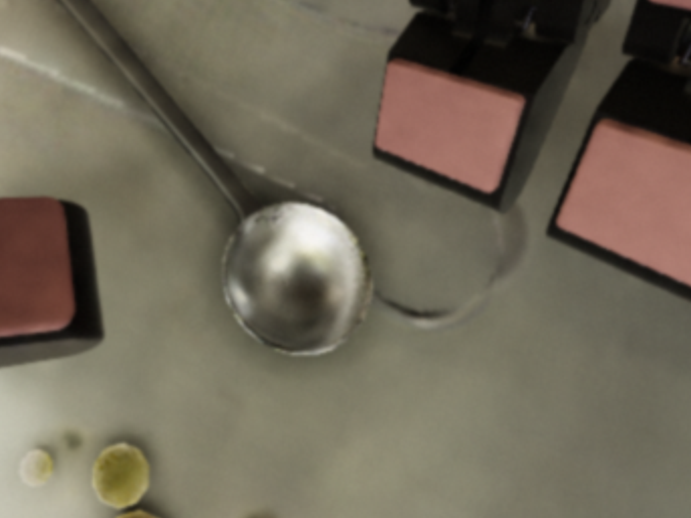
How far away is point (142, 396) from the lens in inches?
5.94

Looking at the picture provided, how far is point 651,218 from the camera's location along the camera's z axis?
104mm

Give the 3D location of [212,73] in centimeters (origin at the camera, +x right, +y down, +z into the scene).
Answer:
(-4.1, -5.7, 17.1)

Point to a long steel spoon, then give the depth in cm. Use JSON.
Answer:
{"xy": [319, 267], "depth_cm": 16.7}

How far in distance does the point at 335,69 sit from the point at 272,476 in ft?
0.38

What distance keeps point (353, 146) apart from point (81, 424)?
0.11 m

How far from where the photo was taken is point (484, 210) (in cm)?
18.7

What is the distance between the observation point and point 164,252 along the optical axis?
15.8cm

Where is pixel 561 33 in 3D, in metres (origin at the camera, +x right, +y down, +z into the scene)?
(0.032, -0.037, 0.101)

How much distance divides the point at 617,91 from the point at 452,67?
0.94 inches

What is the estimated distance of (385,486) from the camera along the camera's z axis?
0.542 feet

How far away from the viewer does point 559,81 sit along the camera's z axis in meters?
0.11

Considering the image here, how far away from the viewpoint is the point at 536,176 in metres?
0.19

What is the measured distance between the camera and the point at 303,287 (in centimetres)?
16.6
